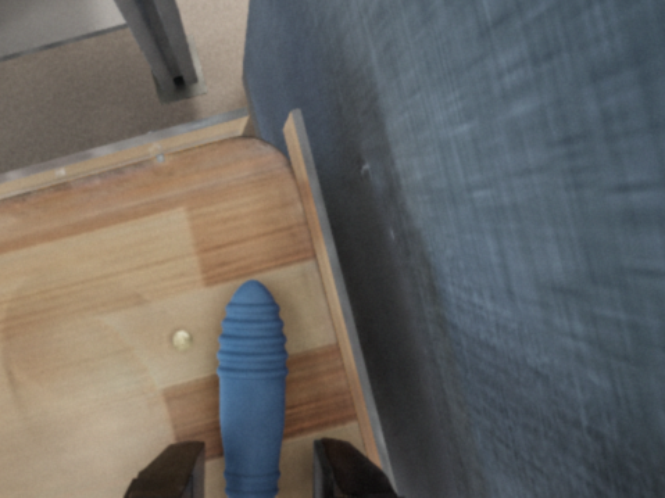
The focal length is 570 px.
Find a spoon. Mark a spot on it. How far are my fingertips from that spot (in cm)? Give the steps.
Where the fingertips would meet: at (257, 467), depth ≈ 18.8 cm
Spoon: at (257, 387), depth ≈ 18.6 cm
Ahead = object depth - fingertip depth = 18.6 - 18.8 = -0.2 cm
Right of the fingertips ≈ 0.0 cm
Down from the fingertips ≈ -2.7 cm
Total distance = sqrt(ahead^2 + right^2 + down^2) = sqrt((-0.2)^2 + 0.0^2 + (-2.7)^2) = 2.7 cm
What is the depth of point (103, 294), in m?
0.20
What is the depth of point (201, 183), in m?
0.20
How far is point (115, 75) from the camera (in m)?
0.71
